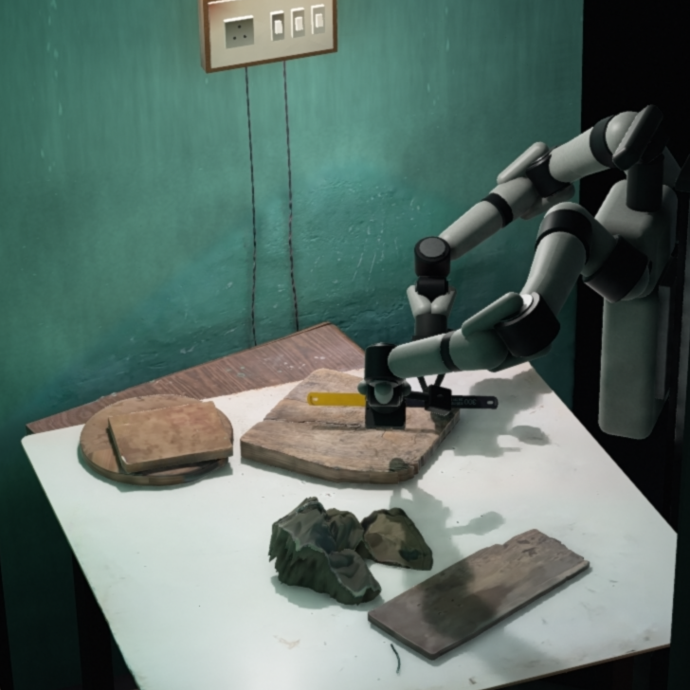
### At what distance from the camera does the grey brown wooden plank @ (499,578) appear? Use meters. Answer in JSON.
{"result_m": 4.10}

### What's the depth of the round wooden board @ (91,435) in this frame? Use meters. Answer in JSON.
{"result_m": 4.45}

### How far apart, point to point, are the rectangular wooden block @ (141,446) and pixel (457,20)? Use meters. Answer in JSON.
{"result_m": 0.97}

### How far away does the olive green cloth @ (301,546) sit from the point where this was shot? Use meters. Answer in JSON.
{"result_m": 4.08}

